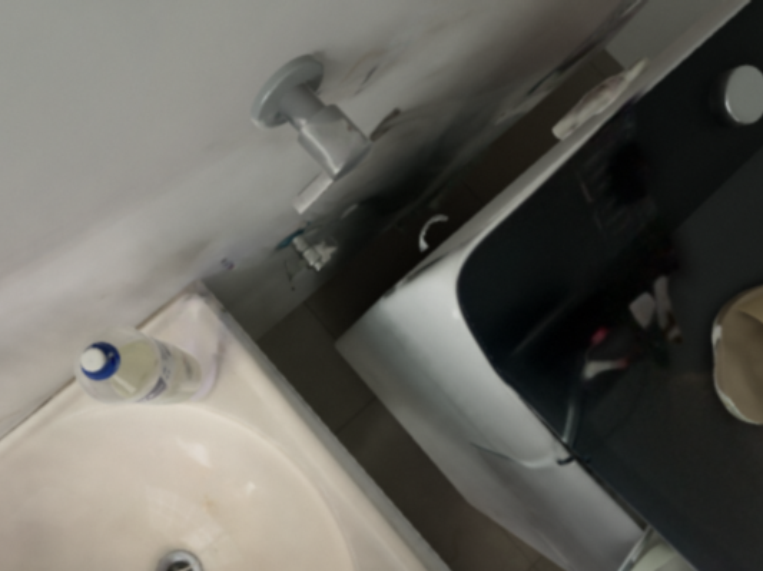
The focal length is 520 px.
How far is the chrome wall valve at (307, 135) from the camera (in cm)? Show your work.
True size ≈ 7.8 cm
Endpoints: (270, 77), (337, 181)
Apparent size = sqrt((337 - 270)^2 + (181 - 77)^2) = 124 px
Depth = focal length * true size / apparent size = 520 * 7.8 / 124 = 32.7 cm
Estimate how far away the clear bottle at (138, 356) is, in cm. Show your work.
True size ≈ 5.9 cm
Endpoints: (138, 330), (138, 403)
Apparent size = 403 - 330 = 73 px
Depth = focal length * true size / apparent size = 520 * 5.9 / 73 = 42.0 cm
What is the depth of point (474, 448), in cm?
79.4
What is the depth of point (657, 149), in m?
0.54
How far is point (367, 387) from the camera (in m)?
1.43
